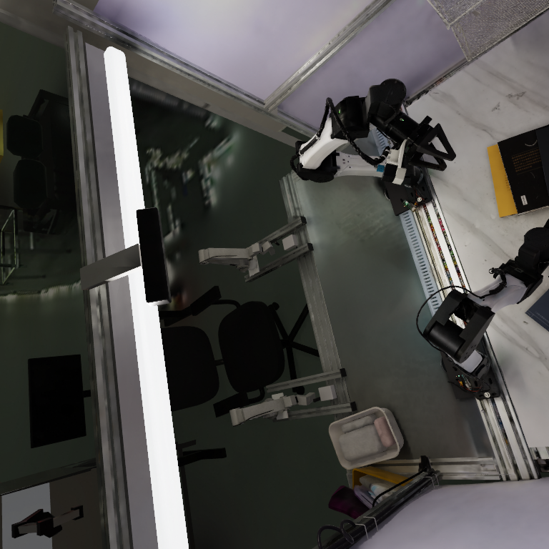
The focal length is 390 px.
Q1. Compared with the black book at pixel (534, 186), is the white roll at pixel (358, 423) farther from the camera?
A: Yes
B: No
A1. A

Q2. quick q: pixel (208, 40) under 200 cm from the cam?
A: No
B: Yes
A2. B

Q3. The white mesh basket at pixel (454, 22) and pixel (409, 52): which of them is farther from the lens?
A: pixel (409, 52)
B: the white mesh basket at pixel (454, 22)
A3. A

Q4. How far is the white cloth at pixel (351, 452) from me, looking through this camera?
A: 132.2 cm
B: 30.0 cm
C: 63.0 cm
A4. A

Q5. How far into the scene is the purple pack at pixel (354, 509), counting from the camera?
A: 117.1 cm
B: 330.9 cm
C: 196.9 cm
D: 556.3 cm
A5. A

